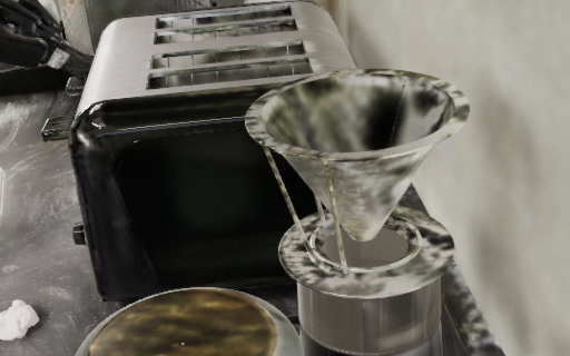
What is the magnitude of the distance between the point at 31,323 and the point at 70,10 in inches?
23.39

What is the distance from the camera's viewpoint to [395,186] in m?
0.423

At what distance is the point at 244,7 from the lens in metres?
0.871

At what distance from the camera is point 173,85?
724 millimetres

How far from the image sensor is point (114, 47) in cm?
78.5

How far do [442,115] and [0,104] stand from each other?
902mm

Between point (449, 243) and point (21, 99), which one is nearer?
point (449, 243)

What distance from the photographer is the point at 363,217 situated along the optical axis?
0.440m

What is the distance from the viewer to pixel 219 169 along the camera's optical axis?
2.211 feet

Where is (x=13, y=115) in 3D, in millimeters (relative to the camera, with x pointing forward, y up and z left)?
(1161, 85, 365)

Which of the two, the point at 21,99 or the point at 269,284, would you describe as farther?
the point at 21,99

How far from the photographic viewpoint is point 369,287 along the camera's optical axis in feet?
1.428

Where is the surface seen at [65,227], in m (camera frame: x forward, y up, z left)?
(0.878, -0.050, 0.224)

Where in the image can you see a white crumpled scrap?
(12, 320)

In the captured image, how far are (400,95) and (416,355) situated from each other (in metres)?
0.142

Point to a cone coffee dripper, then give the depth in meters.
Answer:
(344, 134), 0.476 meters

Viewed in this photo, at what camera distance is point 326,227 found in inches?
19.19

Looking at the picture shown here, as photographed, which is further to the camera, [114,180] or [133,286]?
[133,286]

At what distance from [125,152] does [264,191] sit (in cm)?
11.3
